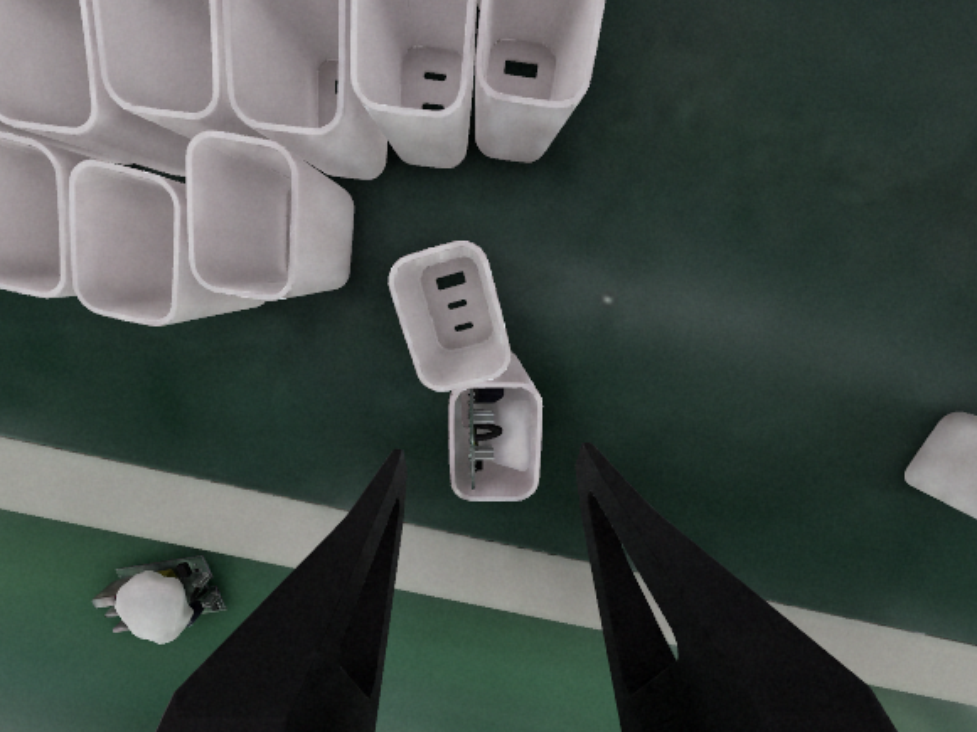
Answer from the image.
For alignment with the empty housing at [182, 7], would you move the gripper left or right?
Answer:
left
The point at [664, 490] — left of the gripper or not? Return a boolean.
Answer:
false
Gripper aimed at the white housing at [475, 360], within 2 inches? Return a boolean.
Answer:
true
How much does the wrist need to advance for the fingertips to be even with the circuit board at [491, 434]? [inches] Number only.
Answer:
0.2
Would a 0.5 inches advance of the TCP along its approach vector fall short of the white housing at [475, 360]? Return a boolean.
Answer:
true
